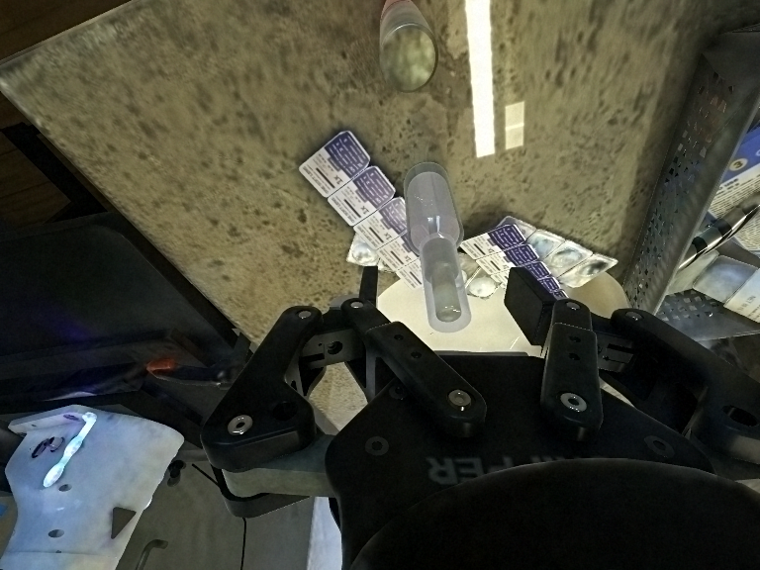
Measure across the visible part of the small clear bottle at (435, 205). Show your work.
Real size ≈ 3.1 cm
Edge pixels: (405, 211), (456, 202)
Size in pixels = √((456 − 405)² + (211 − 202)²) = 52 px
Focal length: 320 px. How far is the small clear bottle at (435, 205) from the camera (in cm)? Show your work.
Depth = focal length × real size ÷ size in pixels = 320 × 3.1 ÷ 52 = 19.1 cm
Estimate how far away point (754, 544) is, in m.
0.032
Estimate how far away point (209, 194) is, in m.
0.251
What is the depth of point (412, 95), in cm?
20.0
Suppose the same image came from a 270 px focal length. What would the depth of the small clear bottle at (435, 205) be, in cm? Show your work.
Depth = focal length × real size ÷ size in pixels = 270 × 3.1 ÷ 52 = 16.1 cm
